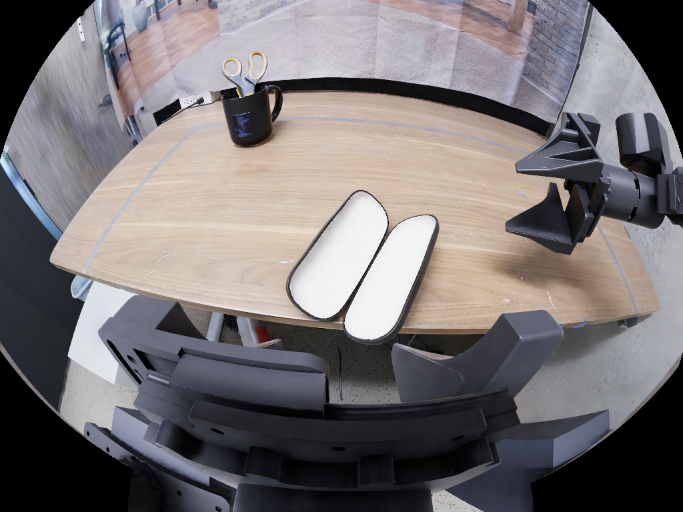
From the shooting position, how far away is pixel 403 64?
0.533 meters

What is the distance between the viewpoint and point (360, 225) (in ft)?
0.943

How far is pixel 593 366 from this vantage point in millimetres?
426

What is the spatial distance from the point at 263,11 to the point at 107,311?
1350 mm

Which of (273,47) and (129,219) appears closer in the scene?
(129,219)

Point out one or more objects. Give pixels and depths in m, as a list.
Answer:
- scissors (249,85): 0.372 m
- glasses case (365,219): 0.292 m
- black cup (256,126): 0.394 m

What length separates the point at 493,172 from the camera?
16.26 inches

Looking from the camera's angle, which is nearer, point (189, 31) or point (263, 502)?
point (263, 502)

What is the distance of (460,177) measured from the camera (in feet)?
1.279

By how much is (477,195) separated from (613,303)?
34.6 centimetres

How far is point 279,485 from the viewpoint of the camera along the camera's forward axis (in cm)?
3.2

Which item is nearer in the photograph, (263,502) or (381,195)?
(263,502)

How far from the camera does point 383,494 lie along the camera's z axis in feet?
0.110

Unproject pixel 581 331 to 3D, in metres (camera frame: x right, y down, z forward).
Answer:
(0.826, 0.260, 0.520)

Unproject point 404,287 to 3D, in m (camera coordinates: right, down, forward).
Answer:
(0.061, 0.031, 0.232)

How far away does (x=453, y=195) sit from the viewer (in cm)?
35.6

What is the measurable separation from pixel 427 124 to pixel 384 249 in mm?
433

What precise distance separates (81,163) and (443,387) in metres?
2.042
